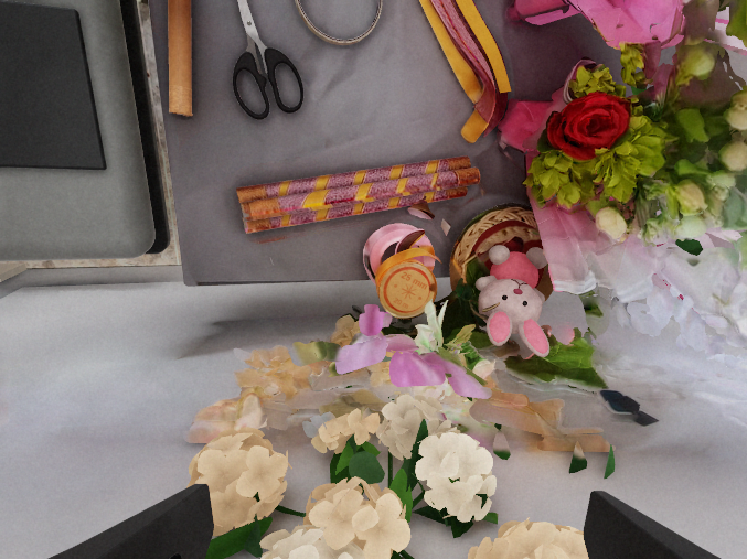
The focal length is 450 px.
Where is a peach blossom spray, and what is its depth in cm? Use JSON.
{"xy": [332, 546], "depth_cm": 20.6}
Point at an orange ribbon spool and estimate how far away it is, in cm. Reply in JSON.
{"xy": [398, 297], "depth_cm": 46.8}
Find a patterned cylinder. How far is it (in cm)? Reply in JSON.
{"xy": [258, 212], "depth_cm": 43.1}
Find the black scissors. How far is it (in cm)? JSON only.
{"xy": [248, 63], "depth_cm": 41.1}
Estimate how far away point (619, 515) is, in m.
0.092
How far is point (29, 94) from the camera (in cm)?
59.3
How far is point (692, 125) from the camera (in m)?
0.366
